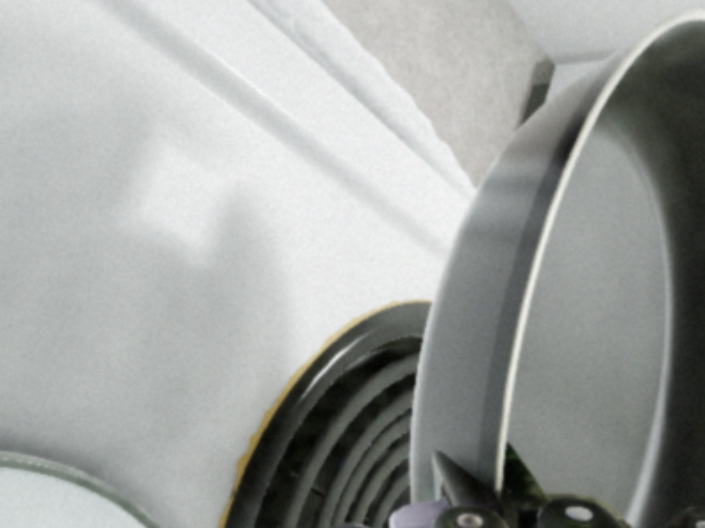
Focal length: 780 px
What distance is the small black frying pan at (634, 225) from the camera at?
approx. 0.263 metres
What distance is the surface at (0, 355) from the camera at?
approx. 0.225 metres
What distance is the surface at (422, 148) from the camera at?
approx. 0.454 metres
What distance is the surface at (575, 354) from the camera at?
approx. 0.237 metres
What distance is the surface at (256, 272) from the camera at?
approx. 0.298 metres
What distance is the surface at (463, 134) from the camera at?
approx. 2.012 metres
